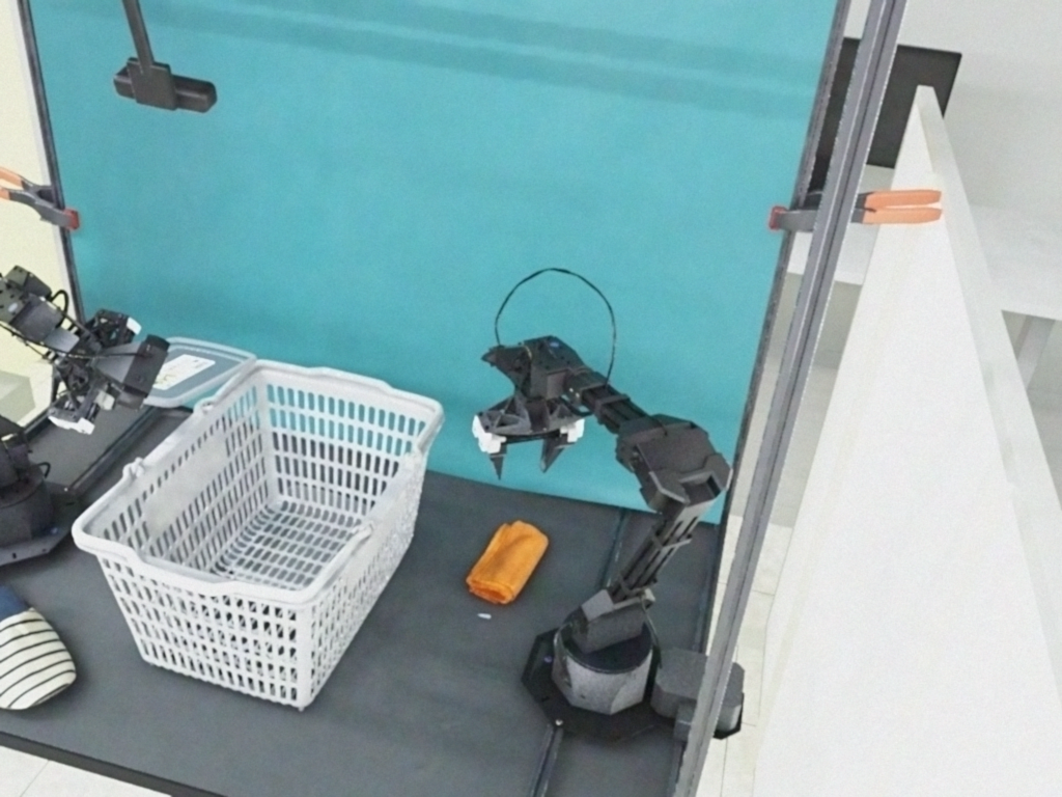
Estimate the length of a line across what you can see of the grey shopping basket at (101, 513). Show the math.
True size ≈ 40.5 cm
Edge pixels: (122, 478), (398, 563)
Size in pixels = √((398 − 122)² + (563 − 478)²) = 289 px
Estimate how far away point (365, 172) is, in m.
1.556
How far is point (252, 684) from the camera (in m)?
1.356
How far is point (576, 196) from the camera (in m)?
1.490
